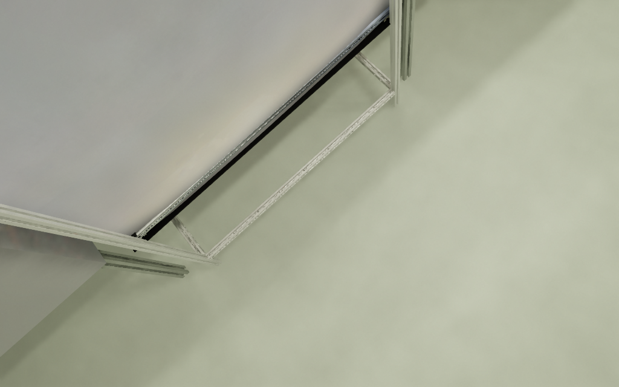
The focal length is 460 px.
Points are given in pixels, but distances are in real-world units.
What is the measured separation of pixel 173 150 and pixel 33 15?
575 millimetres

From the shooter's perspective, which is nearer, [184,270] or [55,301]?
[55,301]

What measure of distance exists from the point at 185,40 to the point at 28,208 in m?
0.548

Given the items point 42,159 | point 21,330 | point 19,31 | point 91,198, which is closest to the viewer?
point 19,31

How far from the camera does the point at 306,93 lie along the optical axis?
62.42 inches

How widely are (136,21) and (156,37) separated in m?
0.065

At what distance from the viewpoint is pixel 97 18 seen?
0.824 meters

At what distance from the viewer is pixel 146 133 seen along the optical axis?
1.155 m

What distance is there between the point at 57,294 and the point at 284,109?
958 mm

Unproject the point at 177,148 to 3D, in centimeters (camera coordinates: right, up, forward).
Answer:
(-37.5, 12.8, 129.4)

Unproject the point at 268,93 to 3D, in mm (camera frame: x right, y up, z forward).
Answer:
(-128, 309, 1406)

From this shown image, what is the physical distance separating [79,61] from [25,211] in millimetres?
404

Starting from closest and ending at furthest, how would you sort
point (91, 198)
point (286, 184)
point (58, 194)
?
point (58, 194)
point (91, 198)
point (286, 184)

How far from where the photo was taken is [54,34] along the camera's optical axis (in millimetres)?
791

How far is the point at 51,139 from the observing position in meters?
0.962

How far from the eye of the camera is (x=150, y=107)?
109.2 cm

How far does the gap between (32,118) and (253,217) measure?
122.5 centimetres

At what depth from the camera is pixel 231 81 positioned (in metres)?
1.232

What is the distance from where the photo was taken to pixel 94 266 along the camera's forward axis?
1508 mm

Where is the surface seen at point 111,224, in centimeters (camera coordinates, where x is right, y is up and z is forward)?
(-60.0, -9.2, 138.0)

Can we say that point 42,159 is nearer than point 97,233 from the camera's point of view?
Yes

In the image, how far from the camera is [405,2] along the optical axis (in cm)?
167.8

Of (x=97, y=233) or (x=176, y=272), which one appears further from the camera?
(x=176, y=272)
